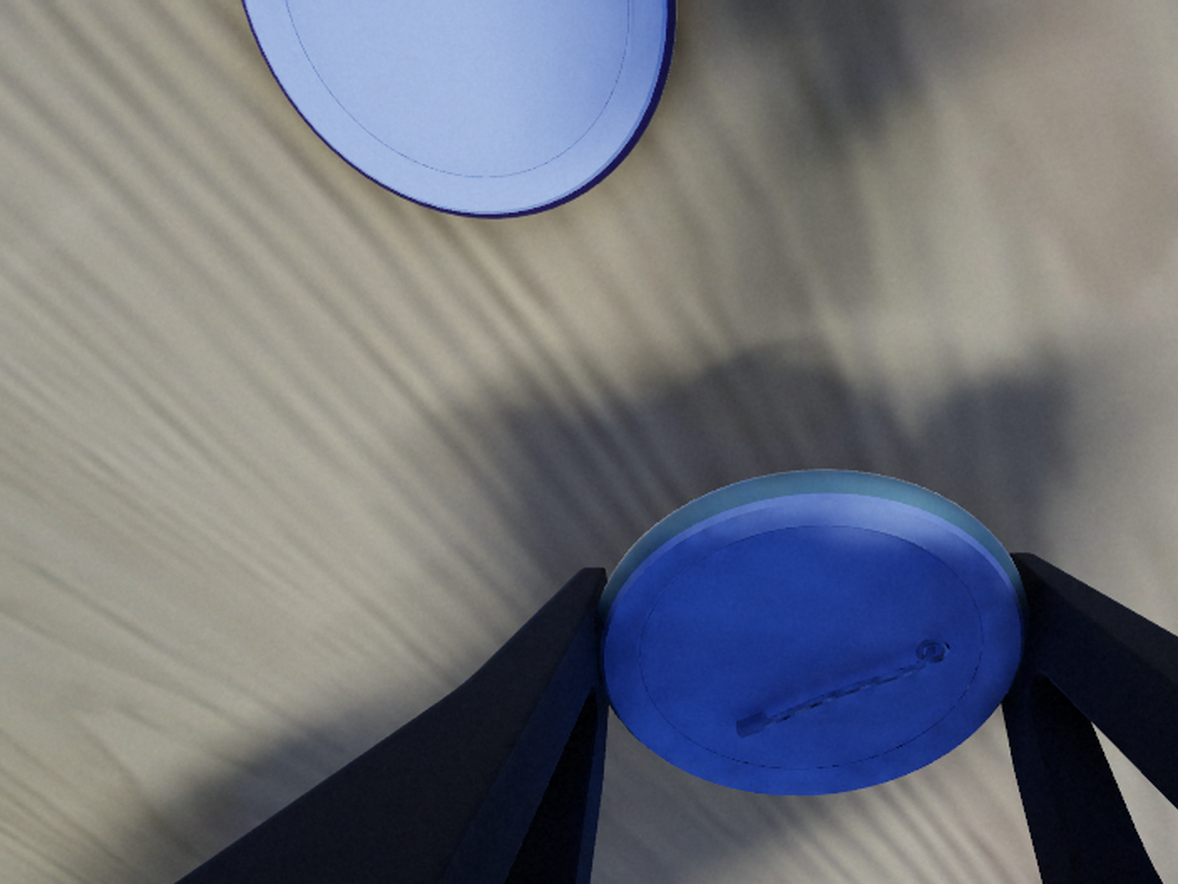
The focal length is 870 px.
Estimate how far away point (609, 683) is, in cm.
9.9
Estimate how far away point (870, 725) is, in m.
0.11
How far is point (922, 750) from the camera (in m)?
0.11
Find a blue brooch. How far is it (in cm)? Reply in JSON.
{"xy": [850, 588], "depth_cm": 9.3}
